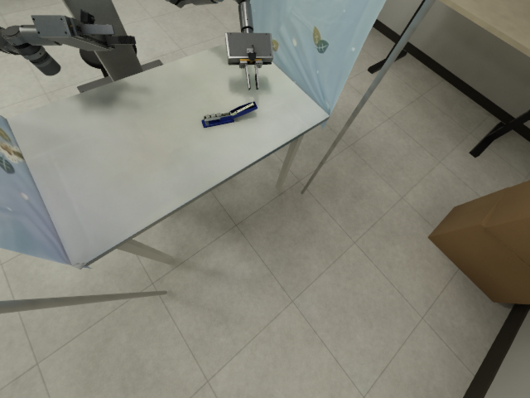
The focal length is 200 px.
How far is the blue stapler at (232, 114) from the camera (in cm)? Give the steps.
Actual span ≈ 22.1 cm
Opposite edges: (202, 124), (257, 107)
Apparent span = √((257 - 202)² + (124 - 107)²) = 58 px
Depth = focal length · actual span / apparent span = 200 · 22.1 / 58 = 76.2 cm
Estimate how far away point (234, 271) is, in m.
1.29
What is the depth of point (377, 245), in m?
1.47
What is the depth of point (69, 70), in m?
1.77
